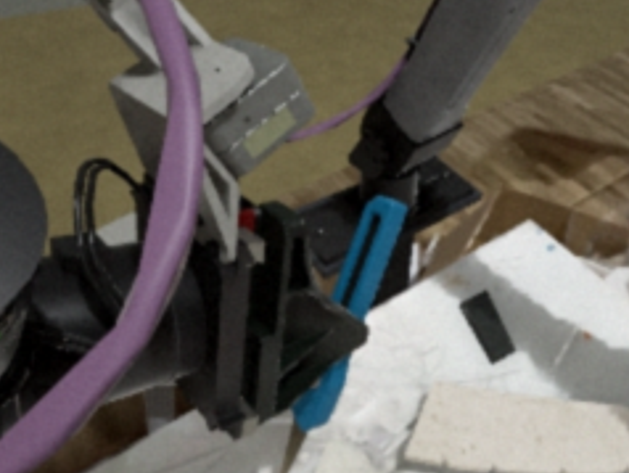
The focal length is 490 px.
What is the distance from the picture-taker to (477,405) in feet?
1.215

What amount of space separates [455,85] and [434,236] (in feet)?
2.819

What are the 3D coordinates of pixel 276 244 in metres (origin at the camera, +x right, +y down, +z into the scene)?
(-0.012, 0.003, 0.202)

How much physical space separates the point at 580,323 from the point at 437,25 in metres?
0.312

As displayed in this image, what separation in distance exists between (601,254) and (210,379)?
3.155 ft

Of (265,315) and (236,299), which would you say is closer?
(236,299)

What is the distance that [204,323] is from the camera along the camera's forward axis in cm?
20.6

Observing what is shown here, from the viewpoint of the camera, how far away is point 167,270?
0.101 m

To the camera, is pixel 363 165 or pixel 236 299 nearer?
pixel 236 299

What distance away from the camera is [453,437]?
1.163 feet

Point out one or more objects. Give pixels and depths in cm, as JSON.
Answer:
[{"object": "long beige foam offcut", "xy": [519, 426], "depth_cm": 35.3}, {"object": "blue utility knife", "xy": [355, 276], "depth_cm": 29.1}]

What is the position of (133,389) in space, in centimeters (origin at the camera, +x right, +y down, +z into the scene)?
(-6.1, 5.6, 20.4)

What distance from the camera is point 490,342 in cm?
43.2

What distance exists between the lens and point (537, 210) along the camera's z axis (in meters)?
0.960

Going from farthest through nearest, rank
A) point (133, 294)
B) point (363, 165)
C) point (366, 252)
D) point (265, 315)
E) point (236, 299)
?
point (363, 165)
point (366, 252)
point (265, 315)
point (236, 299)
point (133, 294)

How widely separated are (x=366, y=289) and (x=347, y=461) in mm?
160

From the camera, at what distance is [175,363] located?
8.10 inches

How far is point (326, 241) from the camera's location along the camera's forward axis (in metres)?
0.523
